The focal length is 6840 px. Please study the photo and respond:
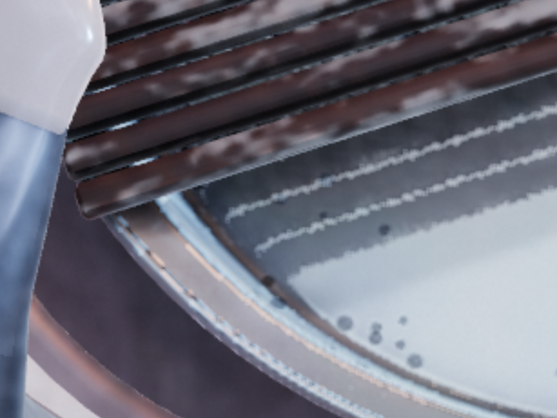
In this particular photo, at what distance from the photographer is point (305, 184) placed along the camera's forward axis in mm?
1378

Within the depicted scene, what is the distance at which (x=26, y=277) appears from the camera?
1.124 metres

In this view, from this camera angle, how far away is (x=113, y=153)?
1341 mm

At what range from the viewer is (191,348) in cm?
144.2

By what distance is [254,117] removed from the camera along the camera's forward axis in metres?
1.344

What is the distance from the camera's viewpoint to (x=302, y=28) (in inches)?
53.11

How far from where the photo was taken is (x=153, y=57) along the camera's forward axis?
1348 millimetres

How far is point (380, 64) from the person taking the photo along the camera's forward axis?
1345 mm

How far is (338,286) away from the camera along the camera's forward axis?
1370 mm
